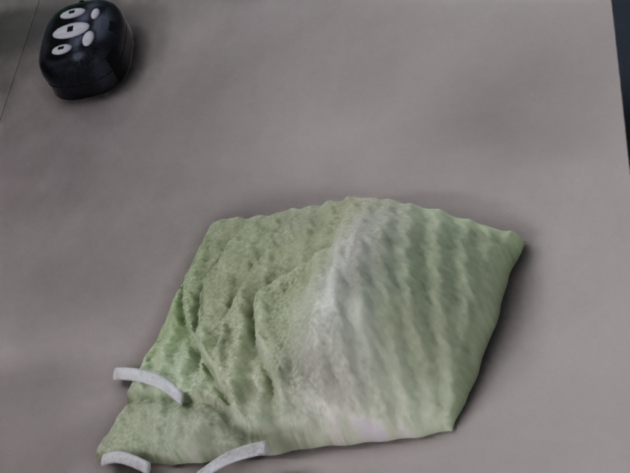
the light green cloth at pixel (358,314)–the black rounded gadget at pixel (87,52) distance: 12 inches
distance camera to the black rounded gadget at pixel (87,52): 32 inches
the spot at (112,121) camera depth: 32 inches
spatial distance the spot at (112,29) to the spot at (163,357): 10 inches
